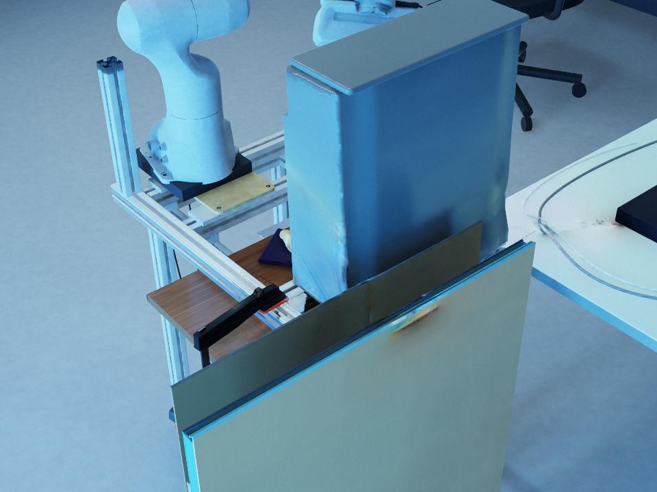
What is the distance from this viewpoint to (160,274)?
216.0 cm

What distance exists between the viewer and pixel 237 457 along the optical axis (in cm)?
132.2

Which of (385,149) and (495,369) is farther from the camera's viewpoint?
(495,369)

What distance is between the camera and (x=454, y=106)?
1548 millimetres

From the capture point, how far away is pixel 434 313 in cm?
147.8

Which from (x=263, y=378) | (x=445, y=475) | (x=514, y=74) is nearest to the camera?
(x=263, y=378)

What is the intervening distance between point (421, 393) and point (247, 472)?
1.134 ft

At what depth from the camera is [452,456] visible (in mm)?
1738

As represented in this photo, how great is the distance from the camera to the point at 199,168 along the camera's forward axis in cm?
191.7

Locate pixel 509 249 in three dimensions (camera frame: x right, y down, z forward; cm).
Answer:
(29.3, 0.5, 158.2)

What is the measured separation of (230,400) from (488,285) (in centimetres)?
44.6

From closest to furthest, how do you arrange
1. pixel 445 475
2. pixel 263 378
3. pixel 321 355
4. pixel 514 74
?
pixel 321 355 < pixel 263 378 < pixel 514 74 < pixel 445 475

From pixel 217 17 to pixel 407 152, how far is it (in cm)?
49.1

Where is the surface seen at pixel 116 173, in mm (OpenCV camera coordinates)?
(-431, -148, 1952)

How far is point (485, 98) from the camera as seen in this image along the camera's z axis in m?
1.591

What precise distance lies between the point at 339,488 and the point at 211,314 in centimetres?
39.5

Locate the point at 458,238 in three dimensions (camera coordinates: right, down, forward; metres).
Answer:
(0.219, -0.012, 1.650)

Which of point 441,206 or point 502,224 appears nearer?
point 441,206

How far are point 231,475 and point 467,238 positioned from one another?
23.56 inches

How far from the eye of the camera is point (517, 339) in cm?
168.9

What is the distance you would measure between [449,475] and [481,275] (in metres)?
0.449

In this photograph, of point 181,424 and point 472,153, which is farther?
point 472,153

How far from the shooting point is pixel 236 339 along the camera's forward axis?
1.671 metres
